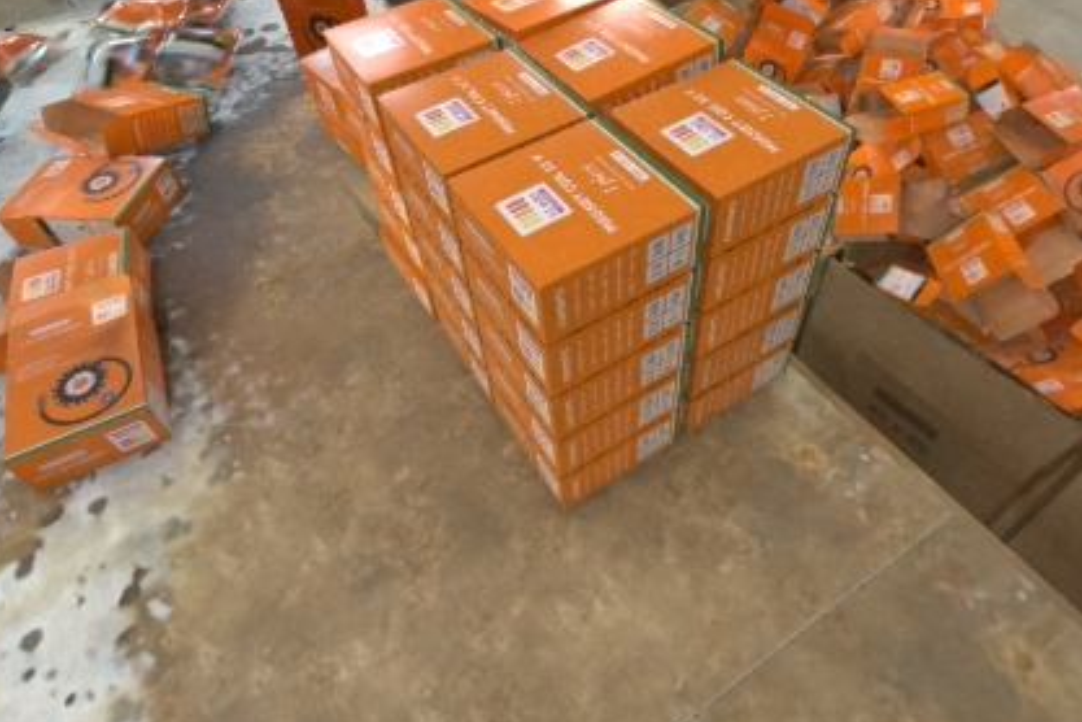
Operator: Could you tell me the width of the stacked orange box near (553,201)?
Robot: 4.6 inches
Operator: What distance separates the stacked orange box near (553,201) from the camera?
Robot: 15.3 inches
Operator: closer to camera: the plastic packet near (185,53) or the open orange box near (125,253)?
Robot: the open orange box
